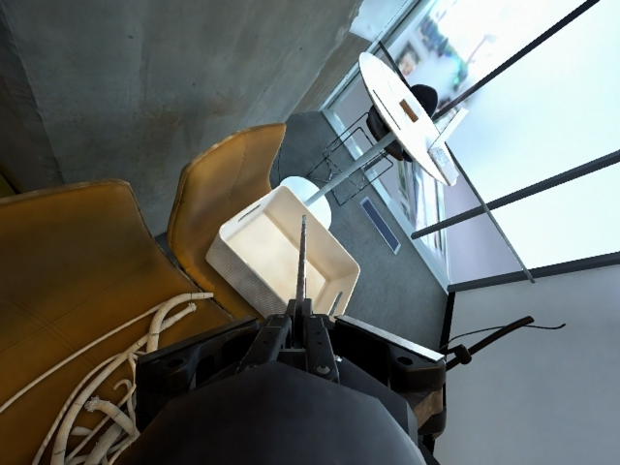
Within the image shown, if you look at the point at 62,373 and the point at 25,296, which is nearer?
the point at 25,296

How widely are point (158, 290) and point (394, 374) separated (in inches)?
22.60

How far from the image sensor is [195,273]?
0.558 m

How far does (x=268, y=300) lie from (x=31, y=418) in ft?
1.366

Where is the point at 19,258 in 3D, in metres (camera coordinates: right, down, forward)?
(-0.356, 0.031, 0.271)

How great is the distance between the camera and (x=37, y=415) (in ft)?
1.185

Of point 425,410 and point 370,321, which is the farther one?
point 370,321

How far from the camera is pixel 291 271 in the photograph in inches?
29.23

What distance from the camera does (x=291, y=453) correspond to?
3.0cm

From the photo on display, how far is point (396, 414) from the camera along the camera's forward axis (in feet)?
0.223

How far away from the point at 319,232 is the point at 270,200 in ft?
0.629

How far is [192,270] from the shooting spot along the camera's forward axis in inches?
21.81

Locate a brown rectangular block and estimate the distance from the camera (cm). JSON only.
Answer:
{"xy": [415, 114], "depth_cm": 118.6}

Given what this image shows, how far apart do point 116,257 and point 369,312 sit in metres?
1.913

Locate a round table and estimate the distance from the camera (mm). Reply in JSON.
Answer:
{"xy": [418, 139], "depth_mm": 1147}

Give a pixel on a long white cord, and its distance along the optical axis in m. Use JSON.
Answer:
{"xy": [8, 402], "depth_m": 0.346}

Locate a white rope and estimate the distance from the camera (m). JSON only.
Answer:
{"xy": [101, 377], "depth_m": 0.409}

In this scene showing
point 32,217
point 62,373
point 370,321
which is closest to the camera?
point 32,217

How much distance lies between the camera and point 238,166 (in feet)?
1.731

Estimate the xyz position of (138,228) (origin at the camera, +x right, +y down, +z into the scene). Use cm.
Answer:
(-31.1, -0.8, 40.0)

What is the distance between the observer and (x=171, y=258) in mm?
1195
